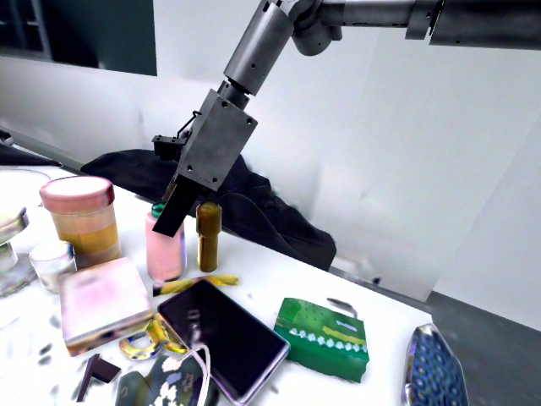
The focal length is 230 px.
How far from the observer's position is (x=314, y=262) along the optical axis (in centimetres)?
119.4

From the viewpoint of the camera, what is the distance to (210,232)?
337mm

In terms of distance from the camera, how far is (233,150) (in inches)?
9.10

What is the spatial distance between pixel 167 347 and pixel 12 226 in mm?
226

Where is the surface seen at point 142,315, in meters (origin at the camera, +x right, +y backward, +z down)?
(-0.146, -0.268, 0.129)

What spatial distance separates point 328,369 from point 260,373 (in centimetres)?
8.1

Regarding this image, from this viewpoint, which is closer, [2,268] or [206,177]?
[206,177]

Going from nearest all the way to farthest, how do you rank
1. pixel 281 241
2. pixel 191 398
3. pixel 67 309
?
1. pixel 191 398
2. pixel 67 309
3. pixel 281 241

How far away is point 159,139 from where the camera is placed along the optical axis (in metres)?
0.27

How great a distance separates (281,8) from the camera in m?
0.24

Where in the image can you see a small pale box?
(92, 299)

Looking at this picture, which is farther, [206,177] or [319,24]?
[319,24]

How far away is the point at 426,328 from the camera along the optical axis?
0.30m

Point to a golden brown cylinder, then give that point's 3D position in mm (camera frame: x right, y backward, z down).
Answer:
(208, 251), at (-94, -355, 73)

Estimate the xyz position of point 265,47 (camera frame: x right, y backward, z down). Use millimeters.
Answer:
(-6, -243, -161)

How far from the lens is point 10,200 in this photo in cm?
29.8

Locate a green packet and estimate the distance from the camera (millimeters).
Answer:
(315, 336), 268 millimeters

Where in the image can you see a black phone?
[238, 362]

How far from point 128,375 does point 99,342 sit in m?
0.07

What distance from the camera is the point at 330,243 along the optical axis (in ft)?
4.53

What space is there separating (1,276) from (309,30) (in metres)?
0.47
